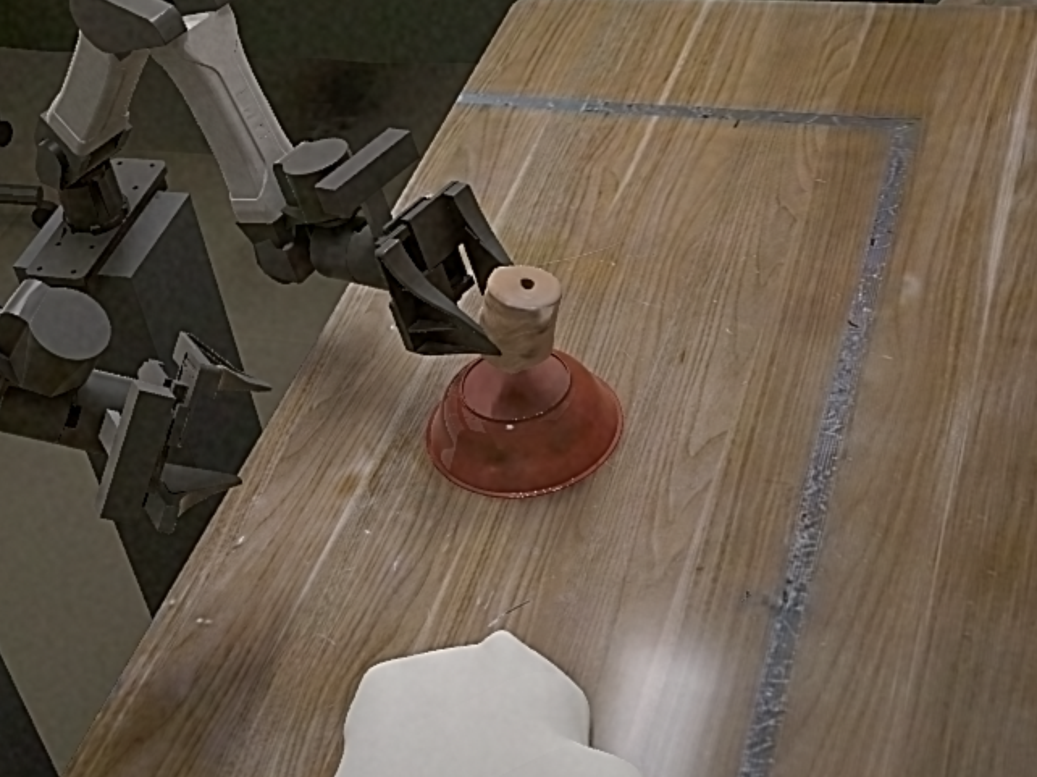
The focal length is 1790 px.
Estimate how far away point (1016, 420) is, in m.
1.39
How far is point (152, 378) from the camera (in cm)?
126.7
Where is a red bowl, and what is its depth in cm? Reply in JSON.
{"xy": [570, 406], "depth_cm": 143.9}
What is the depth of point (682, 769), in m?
1.21
